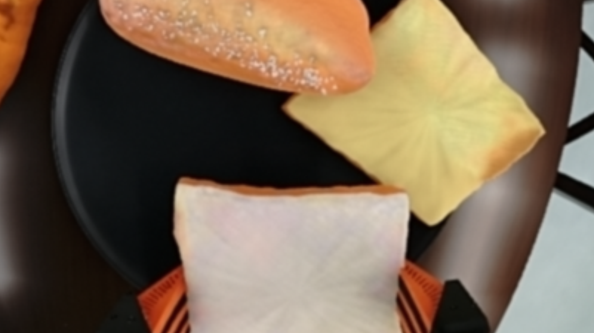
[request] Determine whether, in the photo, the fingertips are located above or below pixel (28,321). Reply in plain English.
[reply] The fingertips appear above pixel (28,321) in the photo.
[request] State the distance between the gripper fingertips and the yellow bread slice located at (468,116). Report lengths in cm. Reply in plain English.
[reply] From the end effector fingertips to the yellow bread slice it is 13.5 cm.
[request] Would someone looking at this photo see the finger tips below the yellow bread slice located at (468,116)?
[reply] Yes.
